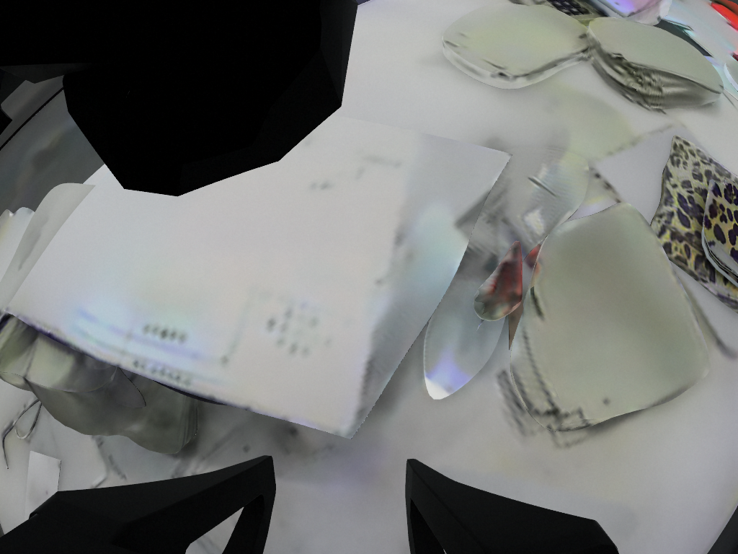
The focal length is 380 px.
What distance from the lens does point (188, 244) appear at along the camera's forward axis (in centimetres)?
17.4

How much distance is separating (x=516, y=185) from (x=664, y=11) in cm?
63.4

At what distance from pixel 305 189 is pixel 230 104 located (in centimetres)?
17.5

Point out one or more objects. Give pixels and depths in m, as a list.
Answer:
- white paper sheet [272, 277]: 0.170 m

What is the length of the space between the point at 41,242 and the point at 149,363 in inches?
5.33

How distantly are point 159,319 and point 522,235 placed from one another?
0.26 meters

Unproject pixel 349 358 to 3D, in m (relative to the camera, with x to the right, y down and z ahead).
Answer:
(-0.008, 0.033, 0.154)

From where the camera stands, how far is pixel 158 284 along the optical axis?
16.3cm

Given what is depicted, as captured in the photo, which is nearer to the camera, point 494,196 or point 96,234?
point 96,234

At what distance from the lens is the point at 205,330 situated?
0.16m

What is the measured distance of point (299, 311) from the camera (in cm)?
16.4

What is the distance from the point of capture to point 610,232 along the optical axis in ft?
0.80

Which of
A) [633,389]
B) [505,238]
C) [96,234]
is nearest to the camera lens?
[96,234]

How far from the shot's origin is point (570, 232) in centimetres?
25.6

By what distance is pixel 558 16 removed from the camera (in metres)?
0.42

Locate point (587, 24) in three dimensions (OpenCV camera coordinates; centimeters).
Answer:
(34.3, -39.5, 43.4)

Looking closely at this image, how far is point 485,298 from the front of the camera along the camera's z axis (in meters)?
0.24

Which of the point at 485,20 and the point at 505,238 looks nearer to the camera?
the point at 505,238
